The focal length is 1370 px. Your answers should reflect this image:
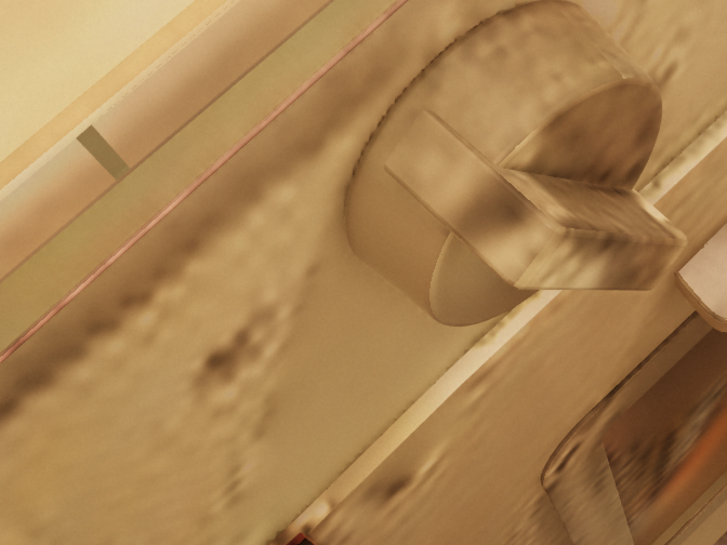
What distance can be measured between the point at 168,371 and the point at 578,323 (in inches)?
3.58

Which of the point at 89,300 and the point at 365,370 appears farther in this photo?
the point at 365,370

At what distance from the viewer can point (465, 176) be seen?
0.461 feet

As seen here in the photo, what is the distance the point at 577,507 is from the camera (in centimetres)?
30.6

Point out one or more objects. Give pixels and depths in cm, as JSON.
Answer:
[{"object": "oven knob", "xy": [526, 158], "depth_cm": 14.3}]

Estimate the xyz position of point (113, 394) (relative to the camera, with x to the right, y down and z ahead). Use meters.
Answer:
(-0.027, 0.013, 0.149)

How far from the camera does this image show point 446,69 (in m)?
0.144

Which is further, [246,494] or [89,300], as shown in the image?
[246,494]

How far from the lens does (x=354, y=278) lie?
168 millimetres

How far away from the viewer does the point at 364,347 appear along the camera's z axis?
18.4cm

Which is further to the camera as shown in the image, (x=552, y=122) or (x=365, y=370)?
(x=365, y=370)

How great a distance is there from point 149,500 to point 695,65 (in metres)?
0.096

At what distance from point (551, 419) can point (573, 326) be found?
0.106 ft

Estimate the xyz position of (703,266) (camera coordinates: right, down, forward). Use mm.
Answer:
(60, -1, 240)

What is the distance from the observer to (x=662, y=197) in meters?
0.211

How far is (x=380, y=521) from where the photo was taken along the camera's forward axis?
0.225 meters

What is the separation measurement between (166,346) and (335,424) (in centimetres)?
5.0

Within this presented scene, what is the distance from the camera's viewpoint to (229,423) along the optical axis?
0.566ft
